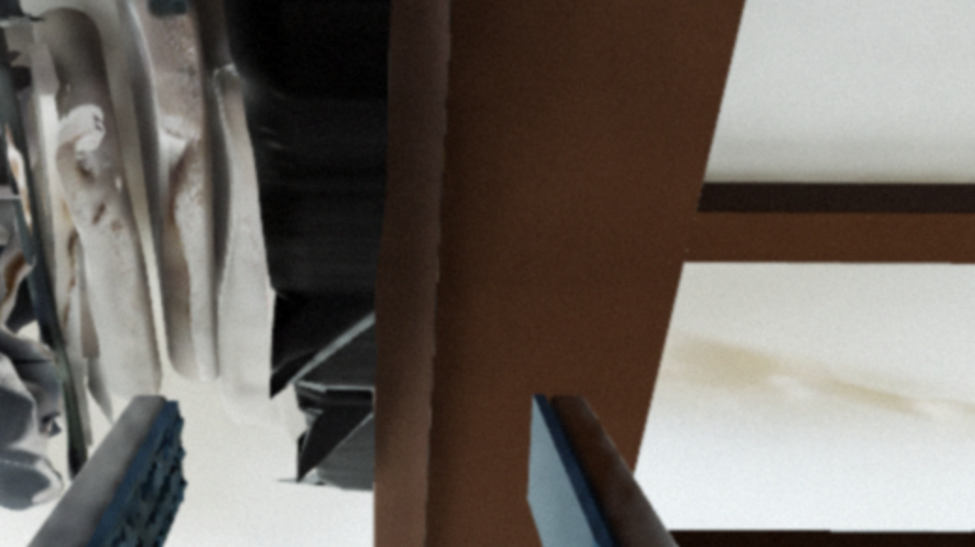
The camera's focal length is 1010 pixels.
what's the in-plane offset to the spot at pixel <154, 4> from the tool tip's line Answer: 0.098 m to the left / 0.079 m up
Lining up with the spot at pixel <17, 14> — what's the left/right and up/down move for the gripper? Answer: 0.150 m to the left / 0.074 m up
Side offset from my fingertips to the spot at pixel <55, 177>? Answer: 0.155 m to the left
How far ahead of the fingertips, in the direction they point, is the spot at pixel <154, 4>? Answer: 0.324 m
